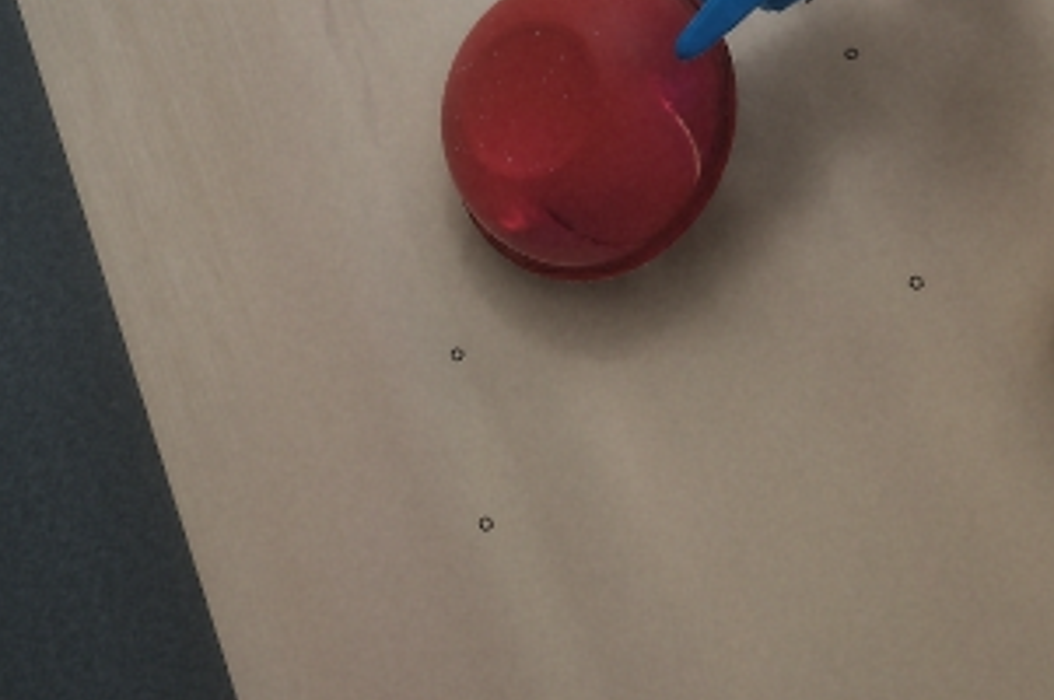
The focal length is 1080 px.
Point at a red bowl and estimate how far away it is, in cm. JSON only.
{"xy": [593, 155], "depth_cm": 48.9}
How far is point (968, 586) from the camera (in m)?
0.50
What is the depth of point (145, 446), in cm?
136.2
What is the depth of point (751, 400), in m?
0.54
